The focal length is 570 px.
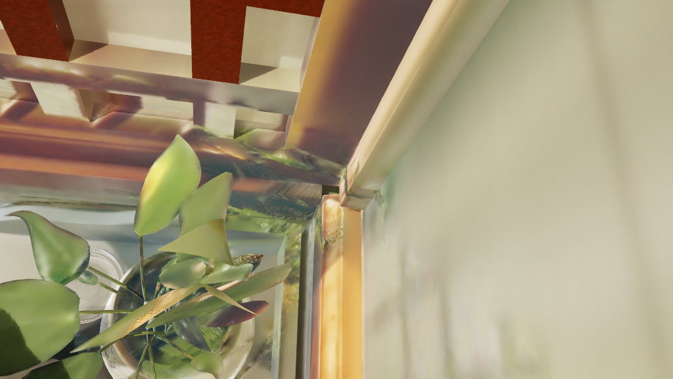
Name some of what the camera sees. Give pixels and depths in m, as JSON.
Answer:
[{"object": "plant pot", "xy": [161, 318], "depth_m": 0.464}]

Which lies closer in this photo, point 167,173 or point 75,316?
point 75,316

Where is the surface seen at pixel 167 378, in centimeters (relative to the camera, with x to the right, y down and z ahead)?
(-16.6, 18.5, 56.1)

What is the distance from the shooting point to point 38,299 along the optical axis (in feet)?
1.445

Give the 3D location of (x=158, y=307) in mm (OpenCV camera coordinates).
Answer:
(-142, 94, 456)

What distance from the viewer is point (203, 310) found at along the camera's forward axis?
49.2cm

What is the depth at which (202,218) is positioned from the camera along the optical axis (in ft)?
1.600

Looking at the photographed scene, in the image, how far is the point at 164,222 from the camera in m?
0.490

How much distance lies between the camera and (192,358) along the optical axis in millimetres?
525

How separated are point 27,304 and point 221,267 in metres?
0.148

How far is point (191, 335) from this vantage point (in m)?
0.524

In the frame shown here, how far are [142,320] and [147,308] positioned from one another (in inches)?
0.41

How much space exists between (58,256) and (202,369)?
6.46 inches

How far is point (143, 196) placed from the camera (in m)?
0.496

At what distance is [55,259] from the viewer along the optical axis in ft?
1.674

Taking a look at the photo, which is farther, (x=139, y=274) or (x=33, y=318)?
(x=139, y=274)

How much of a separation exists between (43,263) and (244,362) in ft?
0.865

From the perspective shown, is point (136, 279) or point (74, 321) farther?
point (136, 279)
